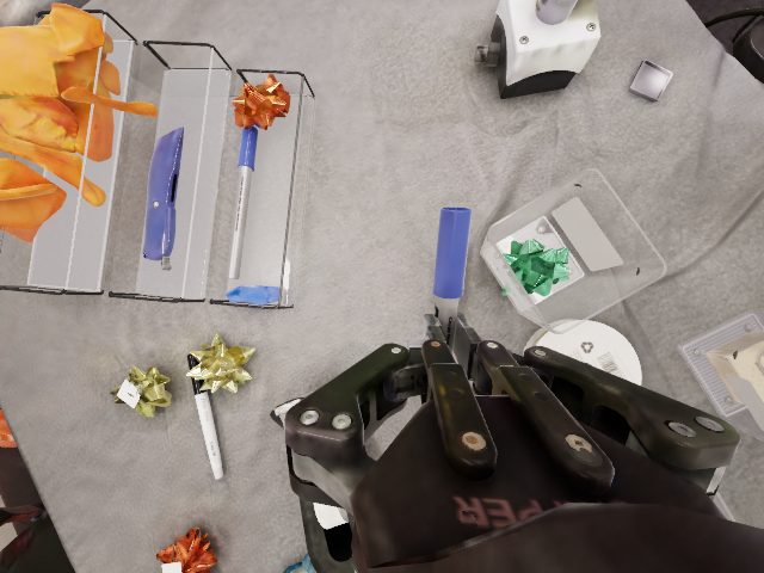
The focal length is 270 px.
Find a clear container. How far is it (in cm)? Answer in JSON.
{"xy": [591, 215], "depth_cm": 23.9}
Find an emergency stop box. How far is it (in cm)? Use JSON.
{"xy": [558, 43], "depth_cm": 24.5}
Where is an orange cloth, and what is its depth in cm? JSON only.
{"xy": [35, 59], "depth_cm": 19.8}
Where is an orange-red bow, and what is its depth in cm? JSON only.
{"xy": [179, 559], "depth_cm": 27.8}
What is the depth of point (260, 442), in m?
0.307
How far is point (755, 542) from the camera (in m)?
0.032
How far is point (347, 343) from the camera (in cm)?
30.4
